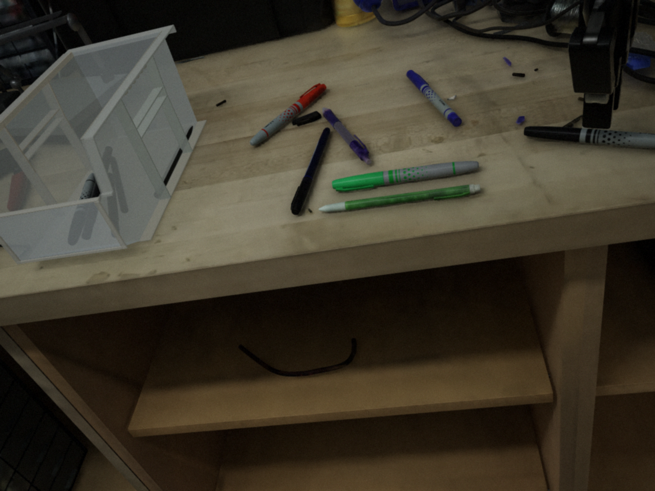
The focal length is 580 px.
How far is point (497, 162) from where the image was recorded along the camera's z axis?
528 millimetres

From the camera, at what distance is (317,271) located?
511 millimetres

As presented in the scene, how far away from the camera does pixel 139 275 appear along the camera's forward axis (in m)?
0.531

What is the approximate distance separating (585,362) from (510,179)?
0.797ft

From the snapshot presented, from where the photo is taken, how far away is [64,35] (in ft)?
3.088

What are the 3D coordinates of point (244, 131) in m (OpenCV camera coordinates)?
(-0.101, -0.139, 0.702)

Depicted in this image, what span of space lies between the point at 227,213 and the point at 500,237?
26.3 cm

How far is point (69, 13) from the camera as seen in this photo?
28.89 inches

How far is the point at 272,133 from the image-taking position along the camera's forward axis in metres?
0.674

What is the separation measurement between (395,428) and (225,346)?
36.7cm

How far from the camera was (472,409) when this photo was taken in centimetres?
102.7

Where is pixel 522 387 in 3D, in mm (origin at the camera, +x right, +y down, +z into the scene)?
(236, 172, 697)

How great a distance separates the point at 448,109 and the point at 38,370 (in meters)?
0.559

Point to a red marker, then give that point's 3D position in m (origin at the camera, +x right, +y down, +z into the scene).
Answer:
(267, 130), at (-0.069, -0.133, 0.666)

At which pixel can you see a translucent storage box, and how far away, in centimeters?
(66, 130), 66.9 centimeters

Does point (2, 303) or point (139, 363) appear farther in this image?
point (139, 363)

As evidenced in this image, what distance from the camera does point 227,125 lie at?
0.726 m

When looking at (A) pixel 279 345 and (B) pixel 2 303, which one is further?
(A) pixel 279 345

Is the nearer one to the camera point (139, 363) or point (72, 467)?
point (139, 363)
